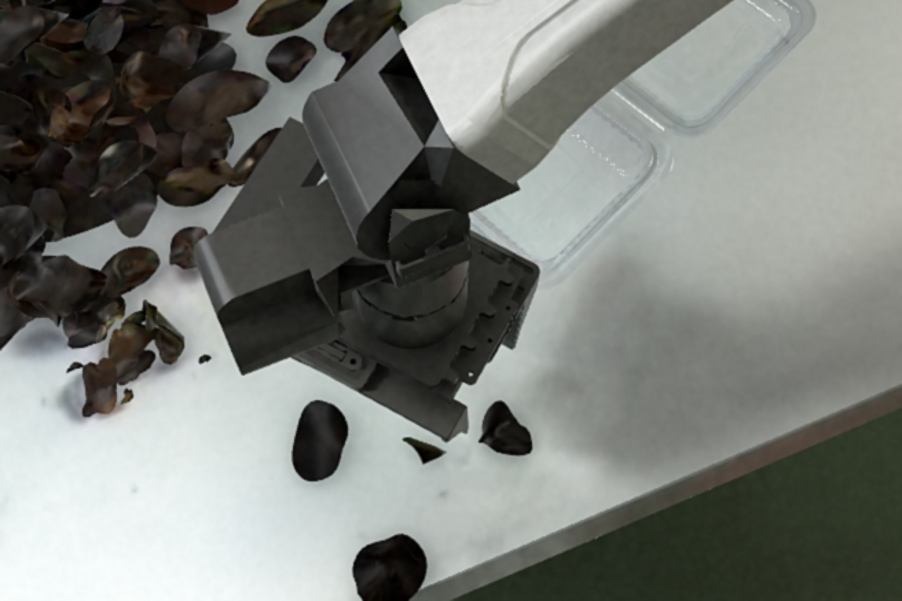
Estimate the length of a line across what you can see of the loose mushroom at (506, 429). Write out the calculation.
Actual size ≈ 3.4 cm
Endpoints: (484, 418), (532, 442)
Size in pixels = √((532 - 484)² + (442 - 418)²) = 54 px
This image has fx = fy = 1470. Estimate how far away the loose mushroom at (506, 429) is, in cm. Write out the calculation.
Depth = focal length × actual size / size in pixels = 1470 × 3.4 / 54 = 92.6 cm
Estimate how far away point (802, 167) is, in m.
0.953
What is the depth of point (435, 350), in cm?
75.1
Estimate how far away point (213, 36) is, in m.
1.014
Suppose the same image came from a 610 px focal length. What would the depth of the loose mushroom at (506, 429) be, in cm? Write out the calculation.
Depth = focal length × actual size / size in pixels = 610 × 3.4 / 54 = 38.4 cm
